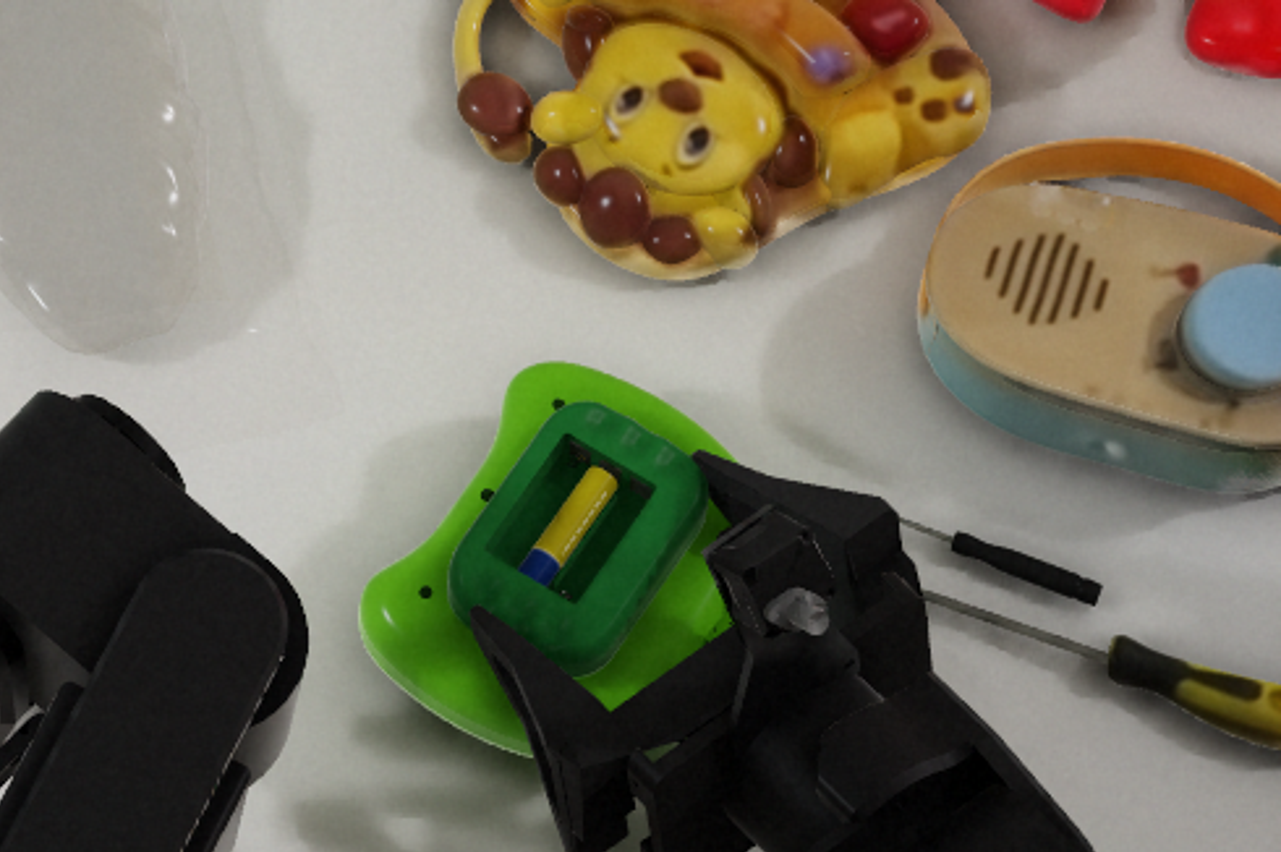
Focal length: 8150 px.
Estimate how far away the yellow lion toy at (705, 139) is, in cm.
254.9
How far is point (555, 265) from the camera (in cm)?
255.2
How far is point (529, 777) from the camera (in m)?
2.482
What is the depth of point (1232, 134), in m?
2.577
